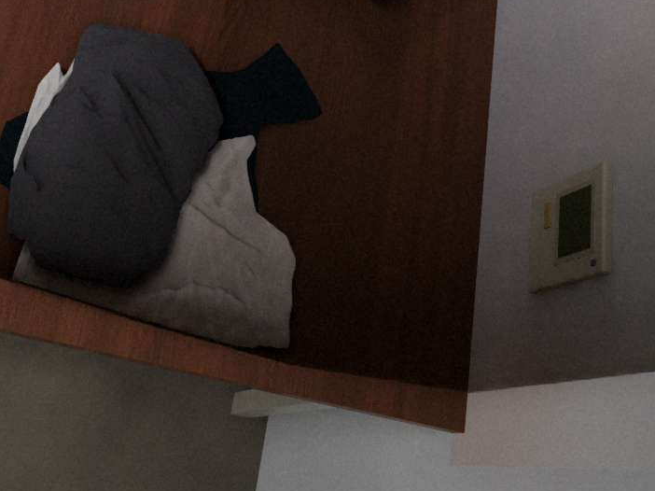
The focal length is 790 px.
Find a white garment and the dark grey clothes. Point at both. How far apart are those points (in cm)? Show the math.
White garment: pixel (246, 276), depth ≈ 92.4 cm
Dark grey clothes: pixel (146, 154), depth ≈ 90.1 cm
Offset across the image ≈ 18.3 cm
Depth offset = 92.4 - 90.1 = 2.3 cm
Straight-line distance = sqrt(offset across the image^2 + depth offset^2) = sqrt(18.3^2 + 2.3^2) = 18.4 cm
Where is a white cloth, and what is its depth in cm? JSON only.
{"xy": [39, 107], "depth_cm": 89.6}
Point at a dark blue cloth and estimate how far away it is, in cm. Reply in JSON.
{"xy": [262, 87], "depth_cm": 101.9}
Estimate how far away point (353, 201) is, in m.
1.028
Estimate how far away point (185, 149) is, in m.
0.928
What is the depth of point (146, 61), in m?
0.934
